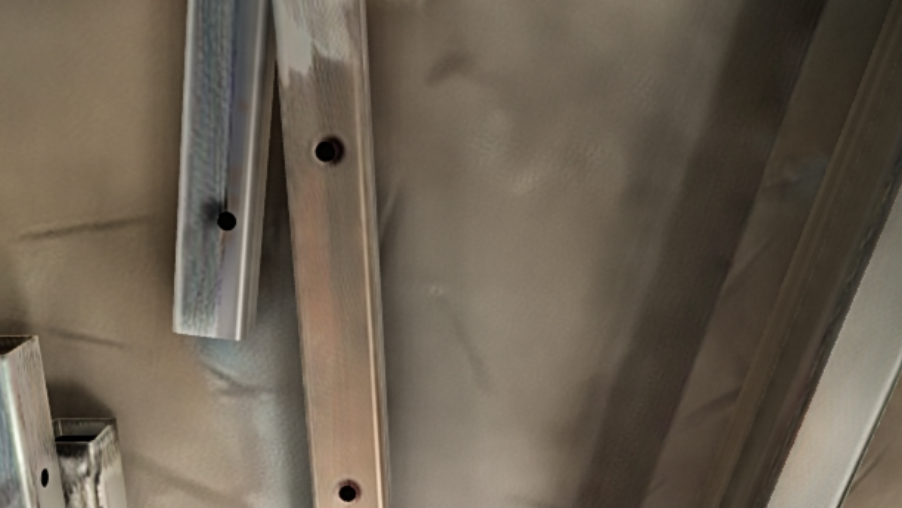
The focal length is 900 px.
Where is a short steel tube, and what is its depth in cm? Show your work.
Location: (349, 395)
Endpoints: (295, 296), (380, 289)
Size in pixels = √((380 − 295)² + (296 − 289)²) = 85 px
True size ≈ 1.7 cm
Distance = focal length × true size ÷ size in pixels = 900 × 1.7 ÷ 85 = 18.0 cm
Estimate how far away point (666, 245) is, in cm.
18.8
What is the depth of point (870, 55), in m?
0.17
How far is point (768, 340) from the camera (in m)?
0.18
